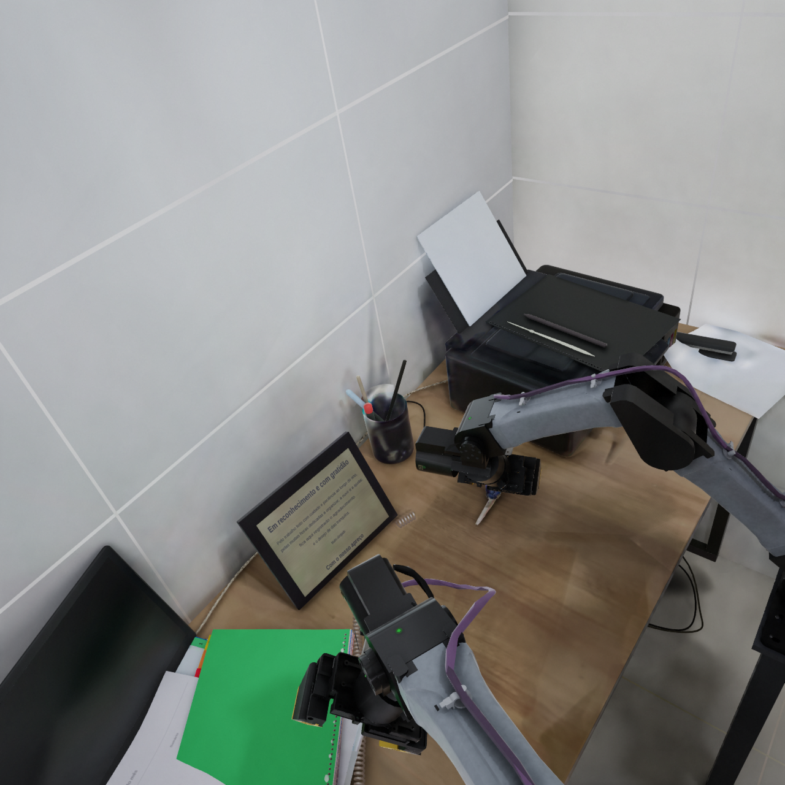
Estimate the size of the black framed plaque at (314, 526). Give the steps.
Physical span ≈ 23.3 cm
Edges: (267, 566), (375, 477)
Span in the image = √((375 − 267)² + (566 − 477)²) = 140 px
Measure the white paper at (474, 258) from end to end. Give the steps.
Physical span ≈ 20.7 cm
Edges: (447, 213), (499, 300)
Span in the image = √((499 − 447)² + (300 − 213)²) = 101 px
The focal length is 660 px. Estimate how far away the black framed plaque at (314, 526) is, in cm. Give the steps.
Depth = focal length × physical span ÷ span in the image = 660 × 23.3 ÷ 140 = 109.8 cm
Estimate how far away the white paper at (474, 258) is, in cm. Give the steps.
Depth = focal length × physical span ÷ span in the image = 660 × 20.7 ÷ 101 = 135.3 cm
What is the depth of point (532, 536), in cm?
109.0
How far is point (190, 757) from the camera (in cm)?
85.9
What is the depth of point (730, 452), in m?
0.80
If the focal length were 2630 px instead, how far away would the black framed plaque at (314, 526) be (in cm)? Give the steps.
Depth = focal length × physical span ÷ span in the image = 2630 × 23.3 ÷ 140 = 437.7 cm
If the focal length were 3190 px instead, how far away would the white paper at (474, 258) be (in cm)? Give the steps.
Depth = focal length × physical span ÷ span in the image = 3190 × 20.7 ÷ 101 = 653.8 cm
